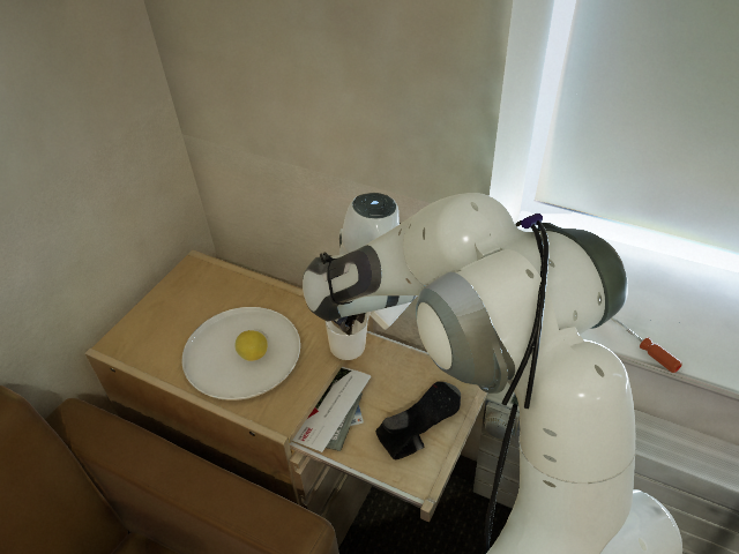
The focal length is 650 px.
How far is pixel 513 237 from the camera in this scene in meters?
0.680

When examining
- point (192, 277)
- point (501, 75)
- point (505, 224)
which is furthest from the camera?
point (192, 277)

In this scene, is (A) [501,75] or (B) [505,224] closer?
(B) [505,224]

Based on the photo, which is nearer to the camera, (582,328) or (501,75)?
(582,328)

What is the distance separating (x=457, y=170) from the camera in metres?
1.311

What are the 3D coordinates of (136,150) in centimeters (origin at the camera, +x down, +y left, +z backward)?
(-29.5, 54.3, -152.8)

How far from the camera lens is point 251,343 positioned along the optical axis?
1449 millimetres

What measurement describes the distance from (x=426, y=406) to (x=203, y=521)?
49.3 cm

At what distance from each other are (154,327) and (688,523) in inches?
52.24

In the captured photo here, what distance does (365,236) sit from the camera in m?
1.016

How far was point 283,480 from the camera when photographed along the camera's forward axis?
146.1 centimetres

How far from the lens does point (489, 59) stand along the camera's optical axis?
1127 millimetres

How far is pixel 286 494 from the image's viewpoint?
1.507 meters

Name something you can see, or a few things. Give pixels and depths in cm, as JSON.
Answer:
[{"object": "white thin booklet", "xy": [338, 392], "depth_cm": 145.8}, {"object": "grey booklet", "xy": [335, 440], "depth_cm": 137.3}, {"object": "black sock", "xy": [420, 414], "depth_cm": 134.1}, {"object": "wooden furniture", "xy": [301, 472], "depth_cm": 140.8}, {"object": "red screwdriver", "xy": [650, 346], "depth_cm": 138.6}, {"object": "yellow lemon", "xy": [251, 350], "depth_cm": 144.6}]

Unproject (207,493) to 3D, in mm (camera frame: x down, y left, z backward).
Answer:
(431, 323, -1302)

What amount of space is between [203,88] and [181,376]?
661 millimetres

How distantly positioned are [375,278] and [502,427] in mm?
836

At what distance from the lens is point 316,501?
1.557m
